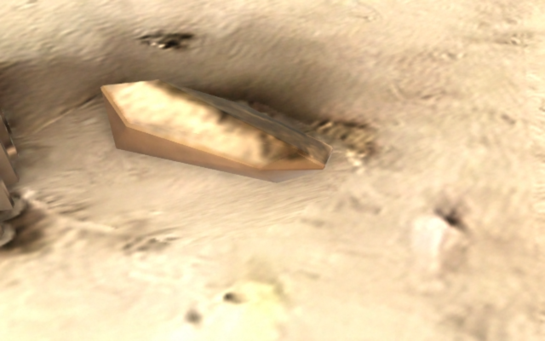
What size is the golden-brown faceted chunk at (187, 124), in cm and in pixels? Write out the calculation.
Physical size: about 21.9 cm
Opposite edges: (105, 107), (331, 155)
Apparent size = sqrt((331 - 105)^2 + (155 - 107)^2) = 231 px
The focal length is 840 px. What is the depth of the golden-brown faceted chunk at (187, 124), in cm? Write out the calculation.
Depth = focal length * physical size / apparent size = 840 * 21.9 / 231 = 79.6 cm
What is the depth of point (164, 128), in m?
0.772
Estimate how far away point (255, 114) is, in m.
0.825
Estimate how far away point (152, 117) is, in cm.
78.2
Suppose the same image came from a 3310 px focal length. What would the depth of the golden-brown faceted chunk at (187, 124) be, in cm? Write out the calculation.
Depth = focal length * physical size / apparent size = 3310 * 21.9 / 231 = 313.8 cm
